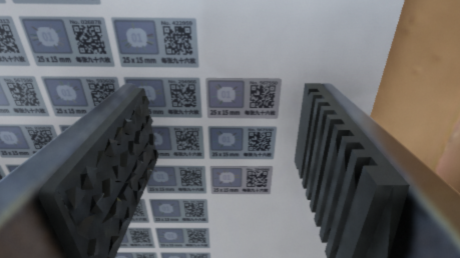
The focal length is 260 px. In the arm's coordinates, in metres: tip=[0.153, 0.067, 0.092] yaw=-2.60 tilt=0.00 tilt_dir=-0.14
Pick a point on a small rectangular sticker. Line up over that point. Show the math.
Small rectangular sticker: pixel (231, 101)
Where the gripper would land: (230, 97)
Offset right in the picture ≈ 0.000 m
Offset up in the picture ≈ -0.001 m
Picture right, in the arm's axes = (cos(yaw), sin(yaw)) = (cos(-2.60), sin(-2.60)) = (-0.857, -0.516)
Picture up, in the arm's axes = (-sin(yaw), cos(yaw)) = (0.516, -0.857)
Move = offset right × picture right + offset up × picture up = 0.000 × (-0.857, -0.516) + (-0.001) × (0.516, -0.857) = (-0.001, 0.001) m
New position = tip + move = (0.153, 0.067) + (-0.001, 0.001) = (0.152, 0.068) m
Length of the move = √((-0.001)² + 0.001²) = 0.001 m
Lined up before moving (within 0.02 m)? 0.001 < 0.02, so yes
